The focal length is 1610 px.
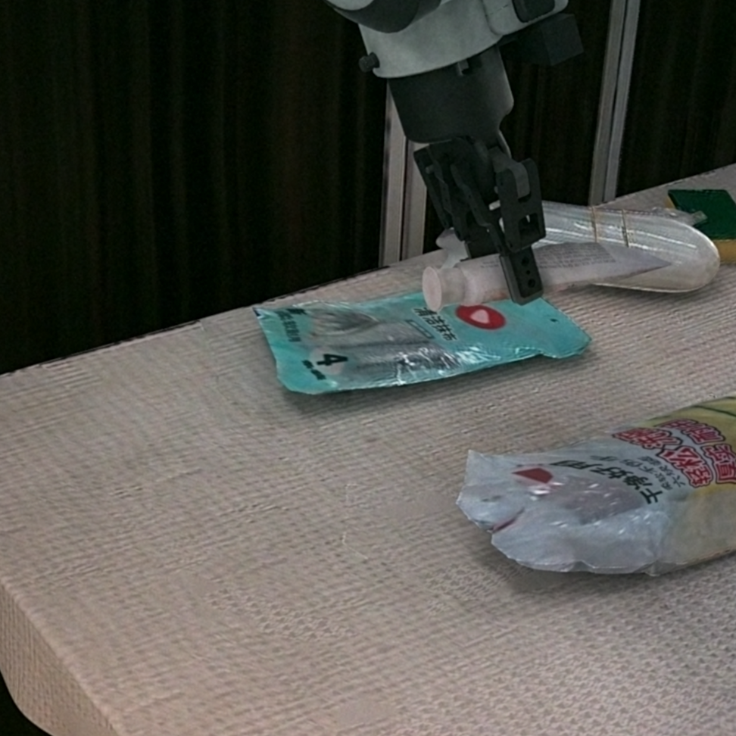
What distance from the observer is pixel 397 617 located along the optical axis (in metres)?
1.03

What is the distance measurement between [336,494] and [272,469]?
0.178ft

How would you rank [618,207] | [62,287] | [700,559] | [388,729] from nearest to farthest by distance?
[388,729]
[700,559]
[62,287]
[618,207]

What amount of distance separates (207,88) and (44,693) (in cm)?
55.7

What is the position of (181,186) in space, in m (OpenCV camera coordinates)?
(-0.162, -0.157, 1.397)

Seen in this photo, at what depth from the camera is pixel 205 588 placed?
41.42 inches

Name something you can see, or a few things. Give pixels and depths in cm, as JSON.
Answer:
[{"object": "white tube", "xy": [609, 259], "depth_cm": 111.8}]

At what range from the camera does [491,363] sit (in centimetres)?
127.8

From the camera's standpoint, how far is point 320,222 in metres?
1.49

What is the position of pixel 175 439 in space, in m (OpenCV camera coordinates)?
(-0.143, 0.053, 1.198)

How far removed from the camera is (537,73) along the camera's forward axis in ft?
5.49

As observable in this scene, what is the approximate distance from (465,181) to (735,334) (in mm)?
411

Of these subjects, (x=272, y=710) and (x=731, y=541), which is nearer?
(x=272, y=710)

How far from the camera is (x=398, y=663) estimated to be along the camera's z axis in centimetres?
99.7

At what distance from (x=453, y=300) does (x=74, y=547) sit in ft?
1.00

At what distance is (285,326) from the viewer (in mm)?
1297

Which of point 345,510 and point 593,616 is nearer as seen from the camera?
point 593,616

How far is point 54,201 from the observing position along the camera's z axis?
4.414 ft
